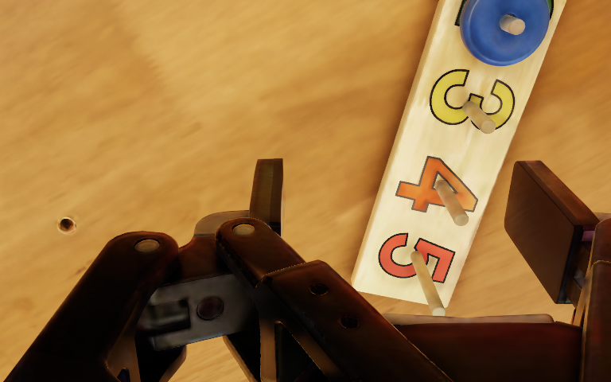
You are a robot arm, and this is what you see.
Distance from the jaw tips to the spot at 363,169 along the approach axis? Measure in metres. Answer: 0.13 metres.
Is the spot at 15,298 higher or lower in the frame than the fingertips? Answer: Lower.
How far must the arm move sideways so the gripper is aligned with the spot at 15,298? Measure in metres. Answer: Left: 0.18 metres.
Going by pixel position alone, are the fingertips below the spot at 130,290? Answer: No.
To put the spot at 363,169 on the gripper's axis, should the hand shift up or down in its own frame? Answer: Down.
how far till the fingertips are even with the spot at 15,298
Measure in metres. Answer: 0.12 metres.
